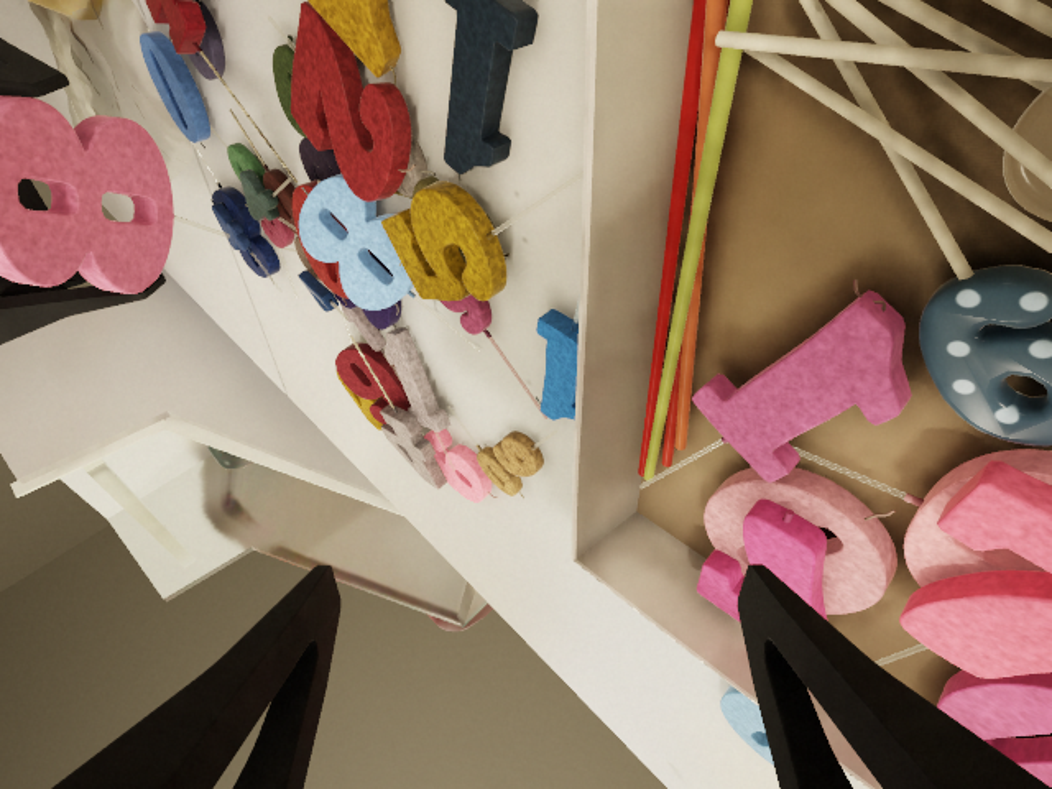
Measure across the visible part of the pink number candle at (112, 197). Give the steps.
Physical size ≈ 6.3 cm
Opposite edges: (104, 290), (119, 116)
Apparent size = √((119 - 104)² + (290 - 116)²) = 175 px
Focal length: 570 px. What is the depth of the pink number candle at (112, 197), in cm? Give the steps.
Distance from the camera = focal length × physical size / apparent size = 570 × 6.3 / 175 = 20.5 cm
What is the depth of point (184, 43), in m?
0.331
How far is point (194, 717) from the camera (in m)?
0.081
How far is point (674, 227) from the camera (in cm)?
18.6
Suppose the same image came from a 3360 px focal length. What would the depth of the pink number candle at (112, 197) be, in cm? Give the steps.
Distance from the camera = focal length × physical size / apparent size = 3360 × 6.3 / 175 = 121.0 cm
